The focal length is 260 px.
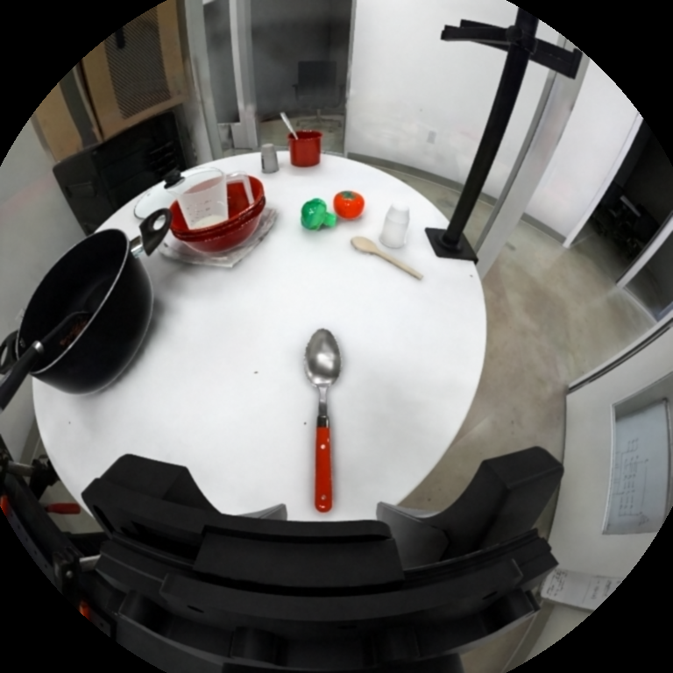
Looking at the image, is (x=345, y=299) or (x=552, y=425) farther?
(x=552, y=425)

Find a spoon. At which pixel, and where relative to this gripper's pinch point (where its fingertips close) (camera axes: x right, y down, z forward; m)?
(326, 370), offset (-0.008, -0.065, 0.157)

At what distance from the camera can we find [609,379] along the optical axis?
724 mm

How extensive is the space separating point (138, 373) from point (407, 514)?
347mm

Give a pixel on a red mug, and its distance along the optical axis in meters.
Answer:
(306, 158), 0.523 meters

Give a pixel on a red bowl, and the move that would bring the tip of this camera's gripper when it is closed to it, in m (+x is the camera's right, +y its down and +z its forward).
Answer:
(211, 244), offset (-0.177, -0.236, 0.198)

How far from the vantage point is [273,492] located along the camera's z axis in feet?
0.725

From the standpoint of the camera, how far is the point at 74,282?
0.288 metres

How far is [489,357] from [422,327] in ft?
3.428

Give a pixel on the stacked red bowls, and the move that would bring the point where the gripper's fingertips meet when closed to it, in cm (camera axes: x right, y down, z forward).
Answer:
(251, 212), offset (-11.7, -27.9, 19.5)

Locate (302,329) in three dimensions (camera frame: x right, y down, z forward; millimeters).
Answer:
(-41, -9, 316)

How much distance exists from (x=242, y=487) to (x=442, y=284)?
37.6cm

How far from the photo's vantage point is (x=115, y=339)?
228 mm

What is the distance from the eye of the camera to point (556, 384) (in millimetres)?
1067

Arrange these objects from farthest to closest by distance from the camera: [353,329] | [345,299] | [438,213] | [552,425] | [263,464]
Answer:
[552,425], [438,213], [345,299], [353,329], [263,464]

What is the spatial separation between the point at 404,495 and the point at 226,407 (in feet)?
0.695

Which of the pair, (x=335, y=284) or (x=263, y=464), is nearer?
(x=263, y=464)

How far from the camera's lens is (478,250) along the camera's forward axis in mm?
709

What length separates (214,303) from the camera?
33.0 cm

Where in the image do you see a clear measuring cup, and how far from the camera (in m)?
[193,189], 0.330 m

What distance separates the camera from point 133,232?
1.382ft

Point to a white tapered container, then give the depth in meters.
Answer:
(394, 234), 0.377 meters

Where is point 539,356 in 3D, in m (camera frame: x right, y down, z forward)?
(1.144, 0.111, 1.151)
